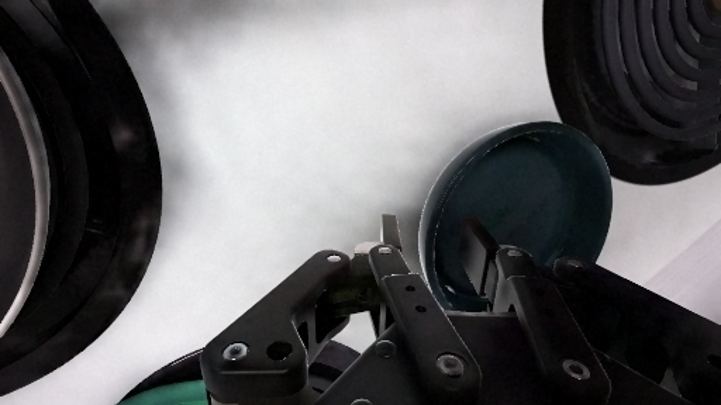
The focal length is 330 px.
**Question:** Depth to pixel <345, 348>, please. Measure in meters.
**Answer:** Roughly 0.213 m

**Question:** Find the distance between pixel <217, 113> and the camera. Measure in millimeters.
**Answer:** Roughly 151 mm

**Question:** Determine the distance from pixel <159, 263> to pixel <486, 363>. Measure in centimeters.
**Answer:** Roughly 15.7 cm

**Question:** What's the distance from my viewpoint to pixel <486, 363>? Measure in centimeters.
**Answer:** Roughly 7.6 cm

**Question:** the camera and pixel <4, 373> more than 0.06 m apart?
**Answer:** Yes

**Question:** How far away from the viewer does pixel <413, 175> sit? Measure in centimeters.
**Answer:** Roughly 18.7 cm

